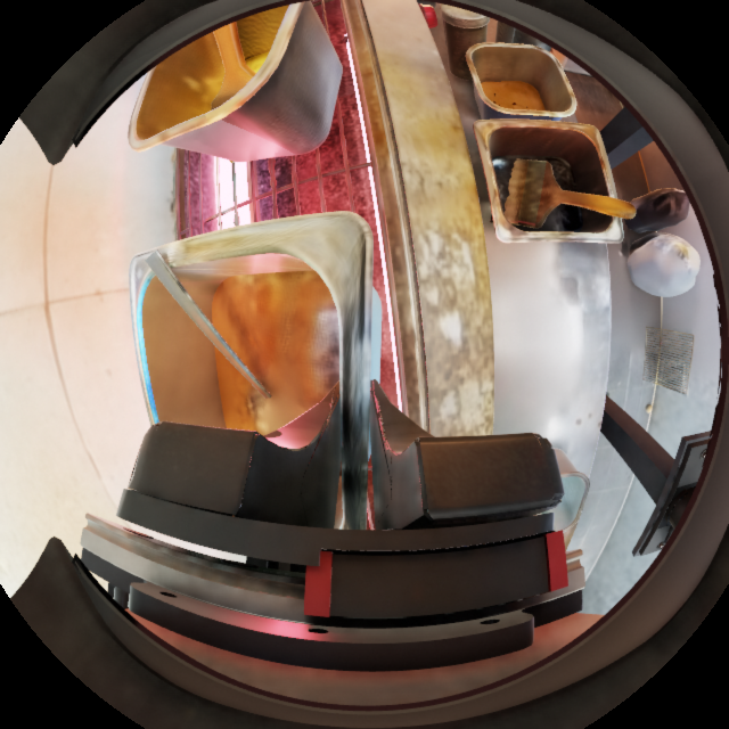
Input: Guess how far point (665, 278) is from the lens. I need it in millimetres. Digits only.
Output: 611
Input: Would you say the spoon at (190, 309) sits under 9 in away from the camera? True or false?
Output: true
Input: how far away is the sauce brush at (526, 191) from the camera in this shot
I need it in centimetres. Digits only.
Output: 29.9
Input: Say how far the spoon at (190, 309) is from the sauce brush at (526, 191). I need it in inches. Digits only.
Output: 15.8
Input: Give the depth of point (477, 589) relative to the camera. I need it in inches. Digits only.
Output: 0.9
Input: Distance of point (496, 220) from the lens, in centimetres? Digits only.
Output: 27.6
